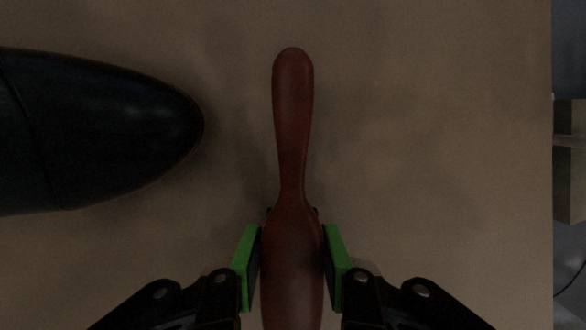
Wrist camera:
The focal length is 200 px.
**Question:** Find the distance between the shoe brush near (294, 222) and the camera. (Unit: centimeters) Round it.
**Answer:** 10cm.

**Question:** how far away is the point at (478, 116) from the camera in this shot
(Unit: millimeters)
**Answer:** 128mm.

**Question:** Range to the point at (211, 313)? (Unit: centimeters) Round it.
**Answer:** 6cm.

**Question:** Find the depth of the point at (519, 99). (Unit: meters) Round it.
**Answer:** 0.13m.

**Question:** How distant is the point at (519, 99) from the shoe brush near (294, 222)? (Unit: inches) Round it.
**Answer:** 6in.

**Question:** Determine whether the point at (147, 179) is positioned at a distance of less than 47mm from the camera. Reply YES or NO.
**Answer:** NO.

